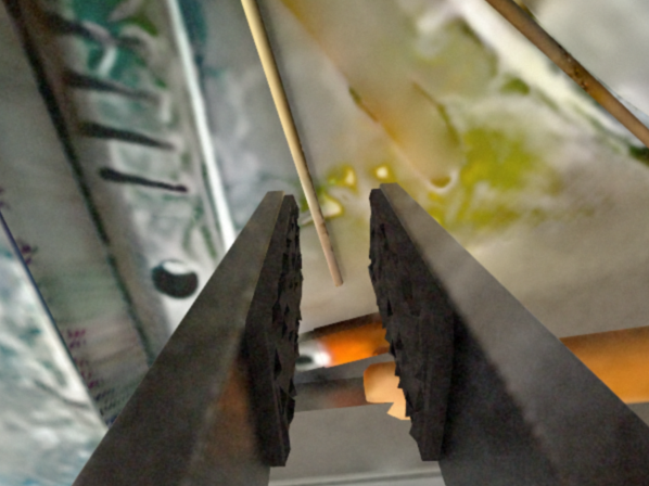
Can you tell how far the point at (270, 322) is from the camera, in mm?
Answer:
That's 43 mm.
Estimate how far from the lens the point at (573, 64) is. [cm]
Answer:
About 16.4 cm.
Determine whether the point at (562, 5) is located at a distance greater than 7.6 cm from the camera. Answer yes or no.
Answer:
yes
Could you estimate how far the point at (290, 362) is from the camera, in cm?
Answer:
It's about 5.7 cm away.
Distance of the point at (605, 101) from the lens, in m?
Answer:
0.171 m from the camera.
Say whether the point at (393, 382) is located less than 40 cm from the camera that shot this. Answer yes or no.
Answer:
yes
